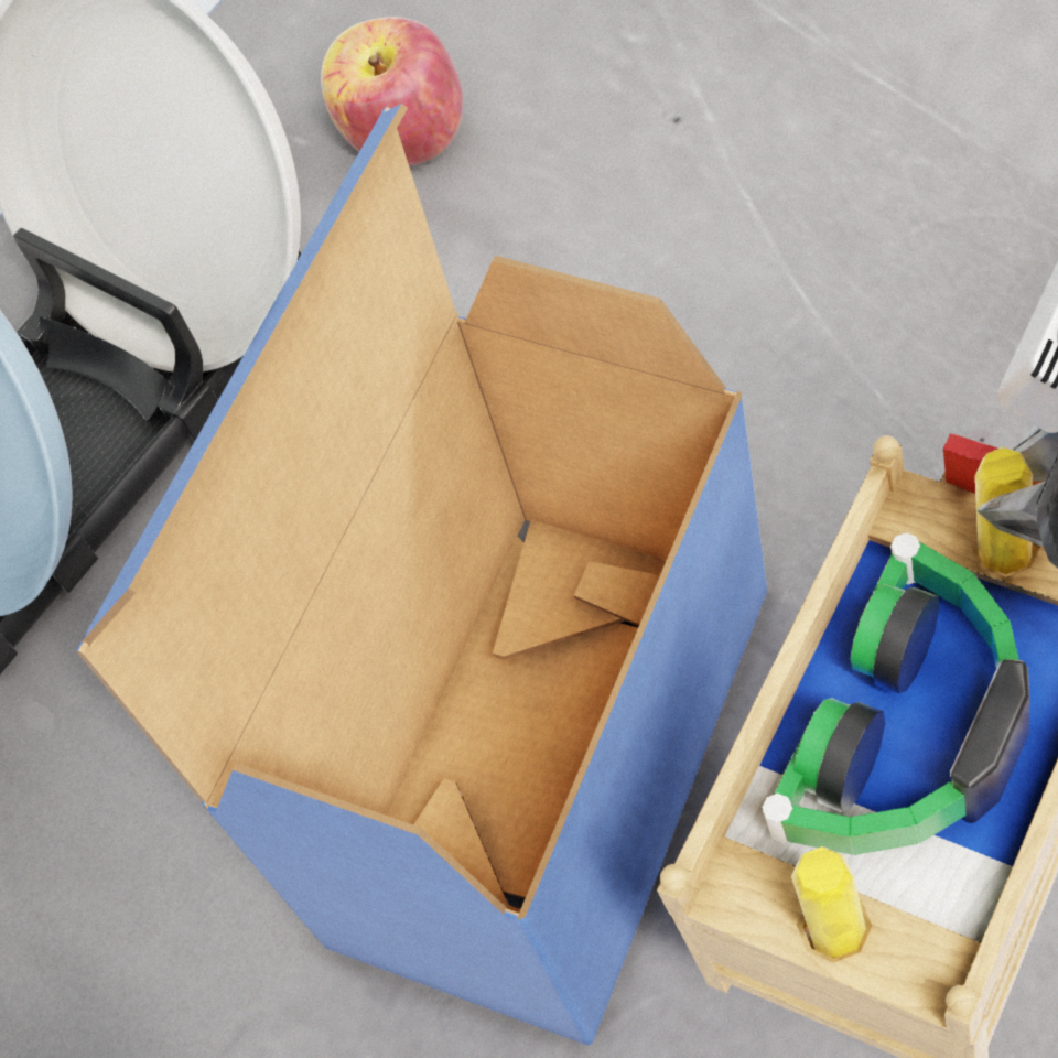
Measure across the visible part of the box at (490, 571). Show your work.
Actual size ≈ 26.8 cm
Opposite edges: (296, 913), (647, 295)
Size in pixels = √((647 - 296)² + (913 - 295)²) = 711 px
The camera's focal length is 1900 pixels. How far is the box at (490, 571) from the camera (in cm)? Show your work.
Depth = focal length × actual size / size in pixels = 1900 × 26.8 / 711 = 71.6 cm
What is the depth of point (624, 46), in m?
1.04
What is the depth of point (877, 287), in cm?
94.2
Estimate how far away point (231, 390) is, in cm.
58.2
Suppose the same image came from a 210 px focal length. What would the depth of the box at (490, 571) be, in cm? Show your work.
Depth = focal length × actual size / size in pixels = 210 × 26.8 / 711 = 7.9 cm
